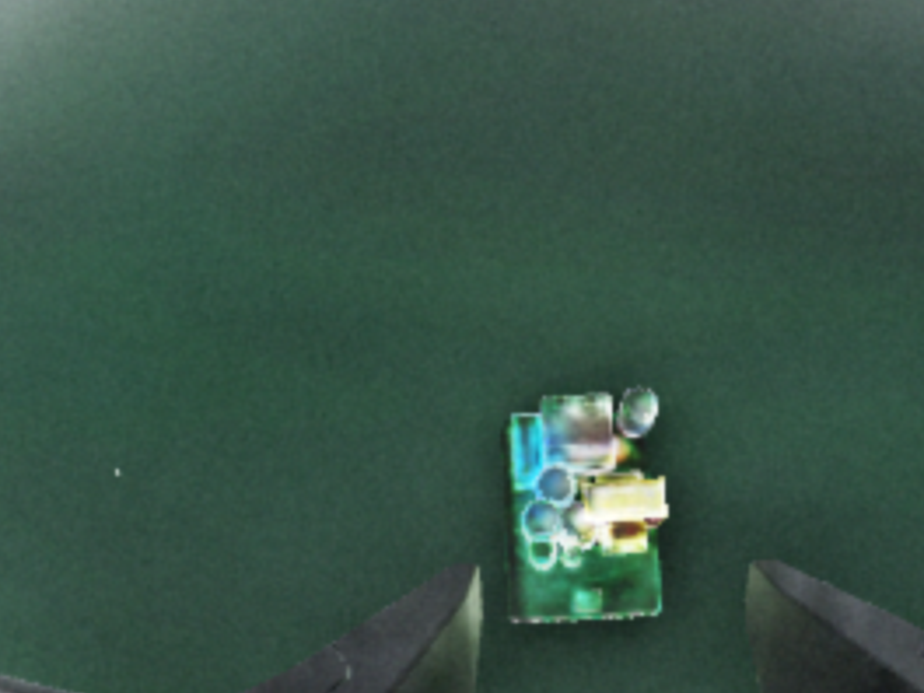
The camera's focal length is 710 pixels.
Query: Please state the horizontal and vertical adjustment that aligns the gripper's axis with the spot at (911, 54). Answer in a sentence.
Result: Correction is 10.8 cm to the right and 11.9 cm up.
Query: Along the viewing direction, how far away is the spot at (8, 526)? Tell me briefly.
Result: Roughly 14.4 cm from the viewpoint.
Query: By how much should the gripper move forward to bring its tips level with the spot at (911, 54)? Tell me briefly.
Result: About 12.0 cm.
